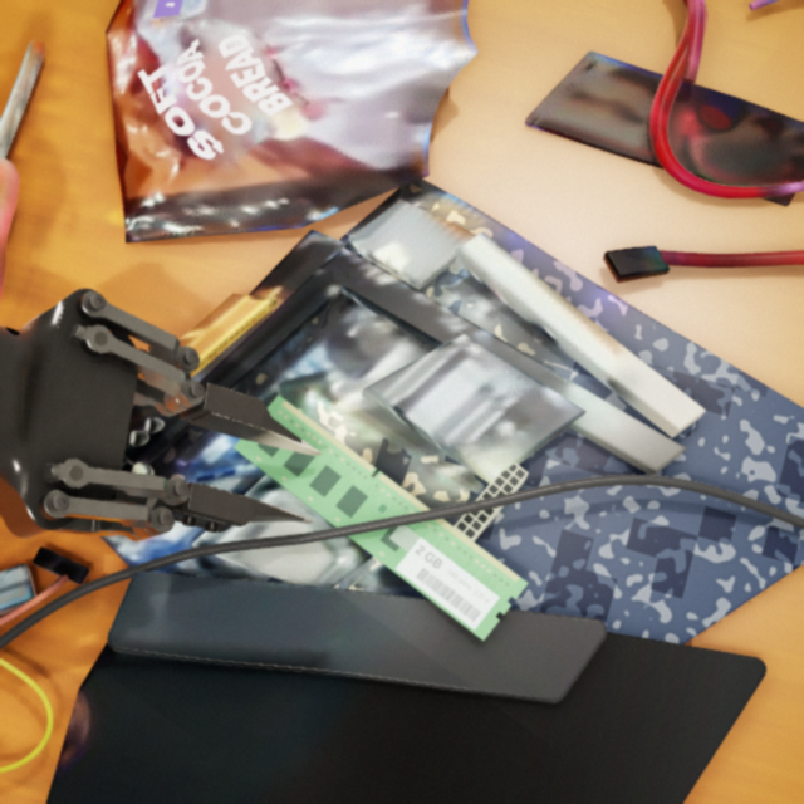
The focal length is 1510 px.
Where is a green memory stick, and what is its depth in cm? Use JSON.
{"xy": [442, 578], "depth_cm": 61.4}
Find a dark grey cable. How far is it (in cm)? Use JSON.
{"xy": [96, 584], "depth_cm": 61.8}
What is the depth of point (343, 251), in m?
0.666
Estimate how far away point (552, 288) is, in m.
0.674
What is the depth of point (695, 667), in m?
0.620
